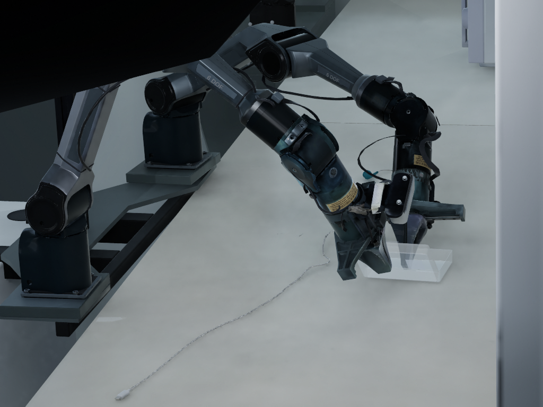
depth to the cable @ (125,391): 2.38 m
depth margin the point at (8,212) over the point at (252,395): 0.78 m
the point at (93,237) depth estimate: 2.94 m
